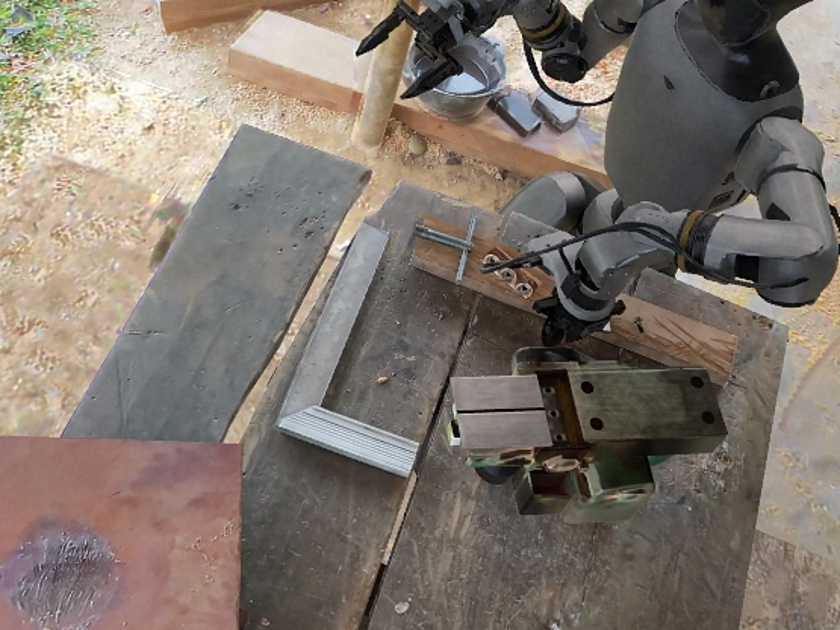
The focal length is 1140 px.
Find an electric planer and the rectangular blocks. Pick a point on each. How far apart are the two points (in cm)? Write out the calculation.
Electric planer: pixel (547, 420), depth ≈ 113.3 cm
Rectangular blocks: pixel (518, 121), depth ≈ 254.7 cm
Offset across the image ≈ 44.9 cm
Depth offset = 254.7 - 113.3 = 141.4 cm
Distance = √(offset across the image² + depth offset²) = √(44.9² + 141.4²) = 148.4 cm
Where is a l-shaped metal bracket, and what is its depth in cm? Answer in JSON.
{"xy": [315, 426], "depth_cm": 124.4}
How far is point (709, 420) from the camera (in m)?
1.148
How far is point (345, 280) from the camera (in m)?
1.370
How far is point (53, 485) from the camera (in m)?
1.109
